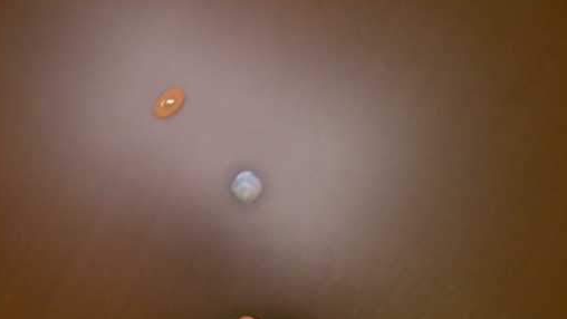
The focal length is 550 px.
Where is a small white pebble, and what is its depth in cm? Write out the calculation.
Location: (247, 181)
Edges: (236, 197), (257, 176)
Apparent span = √((257 - 236)² + (197 - 176)²) = 30 px
True span ≈ 1.5 cm
Depth = focal length × true span / apparent span = 550 × 1.5 / 30 = 27.5 cm
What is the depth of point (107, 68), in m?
0.29
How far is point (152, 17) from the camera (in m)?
0.29
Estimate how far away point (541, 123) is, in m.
0.28
